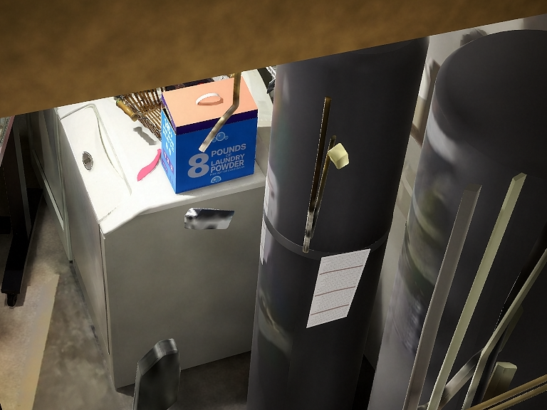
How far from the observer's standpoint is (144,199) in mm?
3303

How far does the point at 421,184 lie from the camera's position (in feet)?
7.36

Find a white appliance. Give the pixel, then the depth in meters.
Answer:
(84, 159), 3.518 meters

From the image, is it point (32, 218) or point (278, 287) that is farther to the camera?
point (32, 218)

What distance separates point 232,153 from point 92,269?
79.0 centimetres

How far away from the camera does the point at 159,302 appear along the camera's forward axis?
3611 millimetres

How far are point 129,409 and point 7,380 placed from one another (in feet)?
1.61

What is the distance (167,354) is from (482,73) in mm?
1212

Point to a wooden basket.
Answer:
(137, 114)

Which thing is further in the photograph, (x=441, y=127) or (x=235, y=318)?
(x=235, y=318)

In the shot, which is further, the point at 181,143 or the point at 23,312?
the point at 23,312

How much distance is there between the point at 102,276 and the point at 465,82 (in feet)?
5.95

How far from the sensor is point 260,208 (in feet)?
11.45

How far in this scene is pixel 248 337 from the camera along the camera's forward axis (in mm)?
3943

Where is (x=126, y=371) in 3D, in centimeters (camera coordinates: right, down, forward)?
(-55.8, 63.4, 379.4)

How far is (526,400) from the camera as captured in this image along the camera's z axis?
243.3 centimetres

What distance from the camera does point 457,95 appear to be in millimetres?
2084

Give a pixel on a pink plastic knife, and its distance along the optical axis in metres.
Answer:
(142, 173), 3.388 metres

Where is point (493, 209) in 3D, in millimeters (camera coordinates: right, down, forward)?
(448, 9, 2041)

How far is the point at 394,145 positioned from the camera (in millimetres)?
2739
